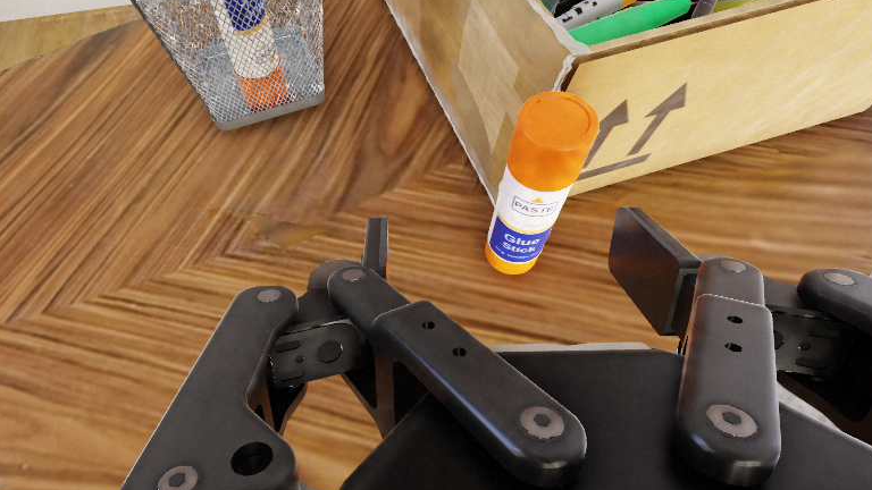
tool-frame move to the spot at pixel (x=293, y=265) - Left 8 cm, down 6 cm and forward 8 cm
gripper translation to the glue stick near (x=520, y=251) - Right 3 cm, down 4 cm and forward 6 cm
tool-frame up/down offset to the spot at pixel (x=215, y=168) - Down 2 cm
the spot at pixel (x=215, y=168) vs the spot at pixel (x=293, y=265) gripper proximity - The spot at pixel (x=293, y=265)
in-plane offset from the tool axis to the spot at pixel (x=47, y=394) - Left 19 cm and down 10 cm
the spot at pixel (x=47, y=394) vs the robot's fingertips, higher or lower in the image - Lower
